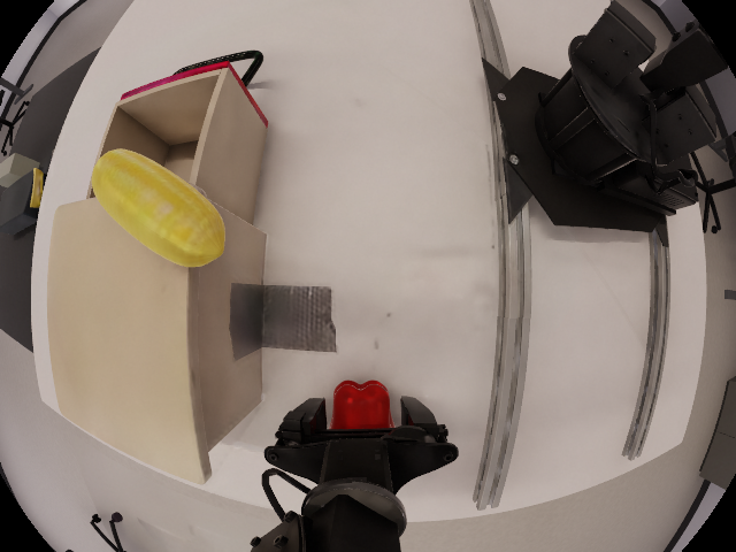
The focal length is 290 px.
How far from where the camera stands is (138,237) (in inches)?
3.40

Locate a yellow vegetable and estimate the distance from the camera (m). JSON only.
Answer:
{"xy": [146, 183], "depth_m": 0.083}

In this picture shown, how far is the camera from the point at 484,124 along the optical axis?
0.222 meters

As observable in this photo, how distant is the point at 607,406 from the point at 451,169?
0.958 ft

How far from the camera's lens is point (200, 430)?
0.112 m

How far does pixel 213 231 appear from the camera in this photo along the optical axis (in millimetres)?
91

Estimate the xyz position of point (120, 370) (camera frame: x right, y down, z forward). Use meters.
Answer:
(-0.134, 0.051, 0.109)

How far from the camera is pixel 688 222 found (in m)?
0.217

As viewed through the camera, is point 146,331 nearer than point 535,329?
Yes

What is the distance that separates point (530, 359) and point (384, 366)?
0.413ft

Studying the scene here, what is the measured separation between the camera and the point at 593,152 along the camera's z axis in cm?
15.2

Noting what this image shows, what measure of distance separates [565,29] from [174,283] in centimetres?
53.1

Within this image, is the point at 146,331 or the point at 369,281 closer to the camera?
the point at 146,331

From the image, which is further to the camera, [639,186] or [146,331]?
[639,186]

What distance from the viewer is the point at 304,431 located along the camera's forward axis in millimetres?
145

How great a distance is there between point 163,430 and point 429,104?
0.308 meters

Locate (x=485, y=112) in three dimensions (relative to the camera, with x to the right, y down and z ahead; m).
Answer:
(0.110, -0.153, 0.223)

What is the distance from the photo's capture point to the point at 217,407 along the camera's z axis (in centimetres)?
13.6
